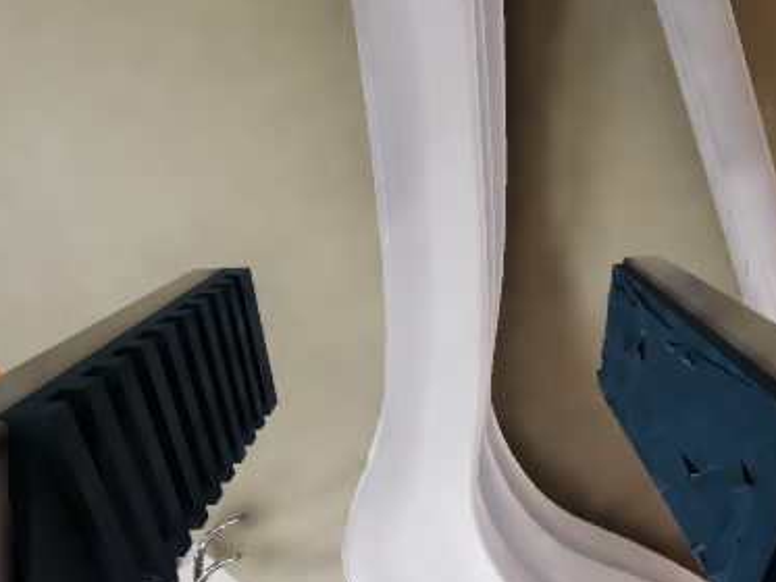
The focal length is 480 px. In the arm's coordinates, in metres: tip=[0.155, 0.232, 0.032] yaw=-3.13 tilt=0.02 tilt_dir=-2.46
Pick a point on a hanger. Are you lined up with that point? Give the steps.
Hanger: at (454, 549)
Where the gripper would land: (432, 285)
Error right in the image ≈ 0.002 m
Error up in the image ≈ -0.078 m
Image right, in the arm's axes = (cos(yaw), sin(yaw)) = (cos(-3.13), sin(-3.13)) = (-1.000, -0.012)
Image up, in the arm's axes = (-sin(yaw), cos(yaw)) = (0.012, -1.000)
Move = error right × image right + error up × image up = 0.002 × (-1.000, -0.012) + (-0.078) × (0.012, -1.000) = (-0.003, 0.078) m
Goal = tip + move = (0.155, 0.232) + (-0.003, 0.078) = (0.152, 0.310) m
Length of the move = √((-0.003)² + 0.078²) = 0.078 m
Lined up (within 0.02 m)? 0.078 ≥ 0.02, so no
